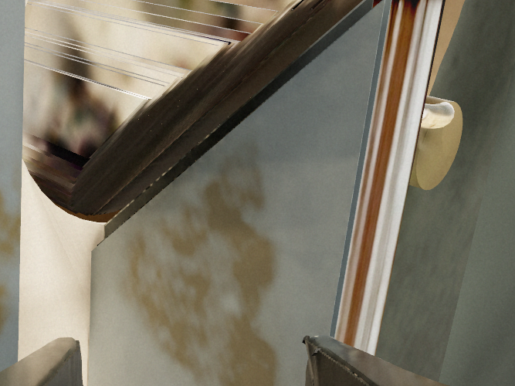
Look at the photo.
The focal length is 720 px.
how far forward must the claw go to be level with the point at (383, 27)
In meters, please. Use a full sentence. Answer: The gripper's remaining advance to be level with the point at (383, 27) is 0.039 m.
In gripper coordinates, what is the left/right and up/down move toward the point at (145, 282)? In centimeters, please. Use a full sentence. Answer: The sideways and vertical offset from the gripper's axis to the point at (145, 282) is 1.2 cm left and 2.6 cm down.
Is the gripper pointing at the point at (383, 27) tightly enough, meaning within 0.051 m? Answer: Nope
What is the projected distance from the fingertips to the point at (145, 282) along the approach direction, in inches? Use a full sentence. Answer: The forward offset of the point at (145, 282) from the gripper's fingertips along the gripper's axis is 3.6 in.
